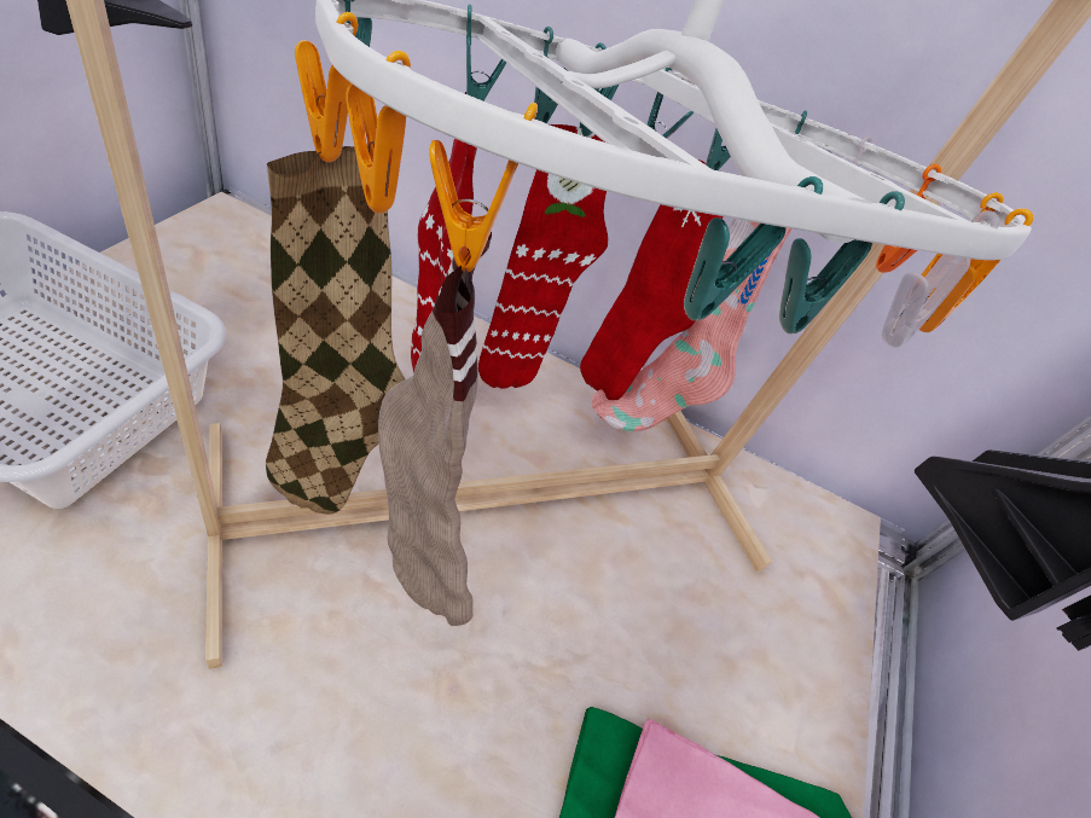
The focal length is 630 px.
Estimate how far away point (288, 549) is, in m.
0.645
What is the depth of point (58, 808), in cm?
47.1
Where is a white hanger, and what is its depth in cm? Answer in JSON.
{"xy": [875, 204], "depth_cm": 26.4}
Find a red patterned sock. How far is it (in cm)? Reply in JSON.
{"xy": [574, 244], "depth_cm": 63.5}
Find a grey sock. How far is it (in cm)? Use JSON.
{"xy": [430, 524], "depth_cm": 38.8}
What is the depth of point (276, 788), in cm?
50.8
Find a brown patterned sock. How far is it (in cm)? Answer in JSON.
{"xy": [332, 219], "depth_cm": 36.1}
